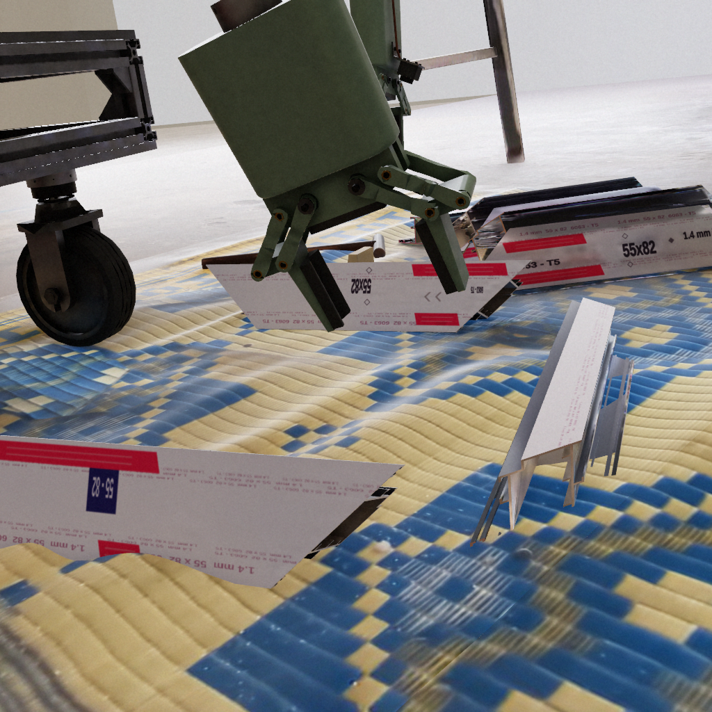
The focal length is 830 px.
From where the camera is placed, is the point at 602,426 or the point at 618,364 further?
the point at 618,364

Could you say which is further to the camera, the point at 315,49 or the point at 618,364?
the point at 618,364

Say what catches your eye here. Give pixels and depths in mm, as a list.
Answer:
- aluminium profile (90,503): 569 mm

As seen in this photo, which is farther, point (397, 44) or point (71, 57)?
point (397, 44)

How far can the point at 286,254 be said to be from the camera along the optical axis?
1.719ft

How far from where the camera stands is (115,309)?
99.0cm

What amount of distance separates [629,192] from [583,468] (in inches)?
31.39

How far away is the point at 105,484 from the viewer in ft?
1.857

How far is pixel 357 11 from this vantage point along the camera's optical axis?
3.255 ft

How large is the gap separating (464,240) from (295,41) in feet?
2.920

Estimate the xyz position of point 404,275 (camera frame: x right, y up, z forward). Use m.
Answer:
(0.056, 0.093, 0.968)

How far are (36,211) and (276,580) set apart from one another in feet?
2.123

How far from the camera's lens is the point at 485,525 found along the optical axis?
550 mm

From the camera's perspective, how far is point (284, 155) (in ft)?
1.583

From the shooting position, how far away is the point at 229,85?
0.466m

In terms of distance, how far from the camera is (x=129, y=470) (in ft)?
1.837

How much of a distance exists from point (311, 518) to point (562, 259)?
66.3cm

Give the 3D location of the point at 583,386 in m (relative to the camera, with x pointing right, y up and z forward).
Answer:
(0.172, -0.023, 0.632)
